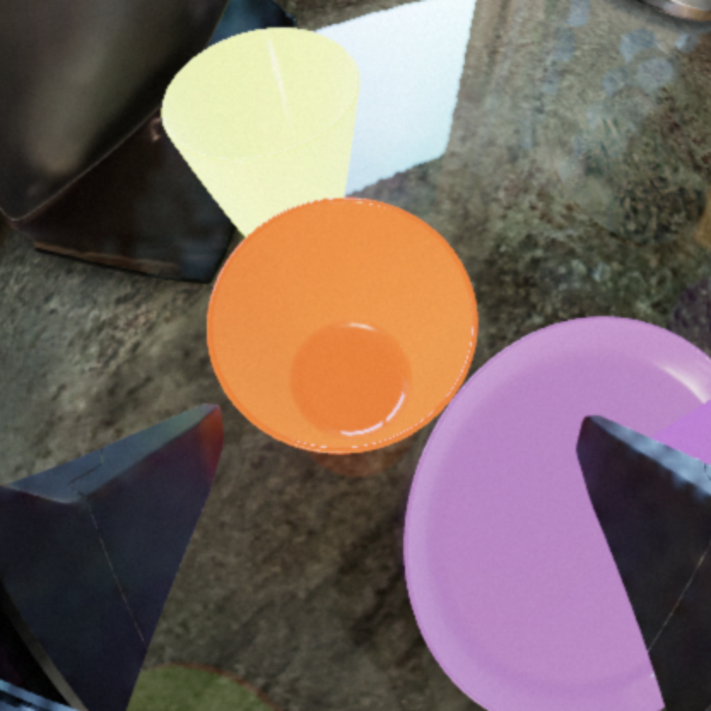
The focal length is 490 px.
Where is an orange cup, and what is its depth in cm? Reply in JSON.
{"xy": [298, 342], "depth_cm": 20.8}
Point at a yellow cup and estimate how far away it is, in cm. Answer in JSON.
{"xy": [262, 105], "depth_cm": 20.8}
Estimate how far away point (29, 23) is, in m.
0.14
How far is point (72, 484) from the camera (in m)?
0.06
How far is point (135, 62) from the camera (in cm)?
19.6
